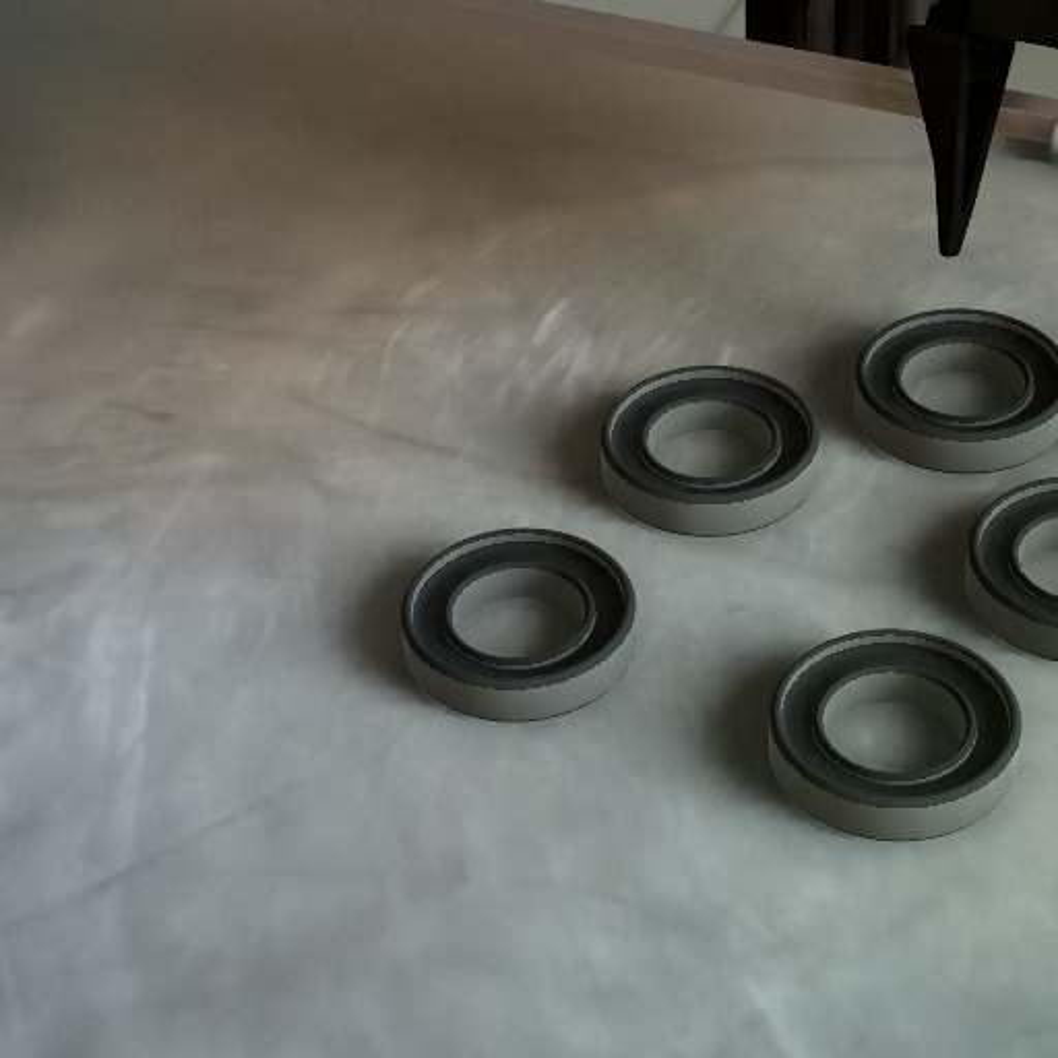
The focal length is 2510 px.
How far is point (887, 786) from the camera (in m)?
0.725
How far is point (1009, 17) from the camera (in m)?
0.787
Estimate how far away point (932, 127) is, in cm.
81.2
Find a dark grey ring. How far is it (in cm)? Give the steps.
Pixel: (802, 753)
Edges: (768, 734), (1020, 734)
Size in pixels = 1020 − 768 = 252 px
True size ≈ 7.3 cm
Distance = focal length × true size ÷ size in pixels = 2510 × 7.3 ÷ 252 = 72.7 cm
